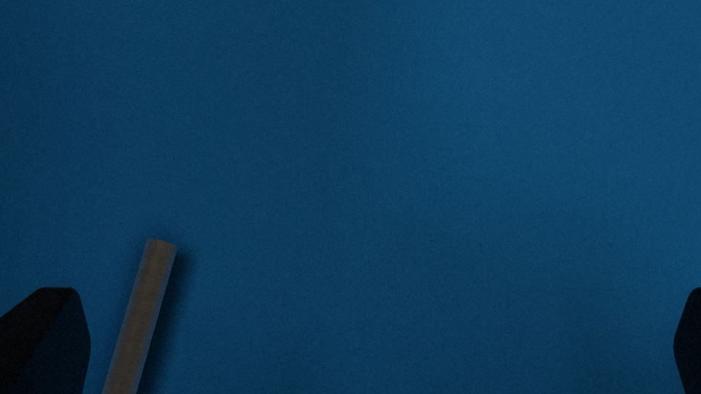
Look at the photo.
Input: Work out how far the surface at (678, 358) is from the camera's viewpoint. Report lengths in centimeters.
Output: About 8.9 centimeters
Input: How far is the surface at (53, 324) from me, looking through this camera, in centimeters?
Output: About 7.7 centimeters
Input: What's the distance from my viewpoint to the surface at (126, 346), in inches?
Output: About 5.3 inches
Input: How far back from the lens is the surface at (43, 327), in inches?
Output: About 3.0 inches
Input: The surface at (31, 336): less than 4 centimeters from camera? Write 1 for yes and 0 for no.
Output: 0
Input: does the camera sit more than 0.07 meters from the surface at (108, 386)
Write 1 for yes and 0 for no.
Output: 1
